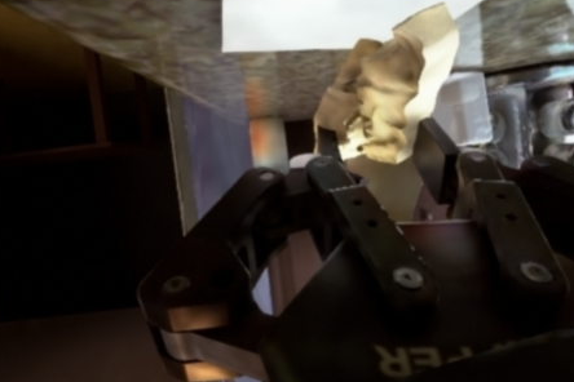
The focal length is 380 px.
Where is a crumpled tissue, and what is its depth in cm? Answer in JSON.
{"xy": [387, 100], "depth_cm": 15.2}
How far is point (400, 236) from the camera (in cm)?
8.5
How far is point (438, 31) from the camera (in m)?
0.120
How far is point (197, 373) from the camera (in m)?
0.088
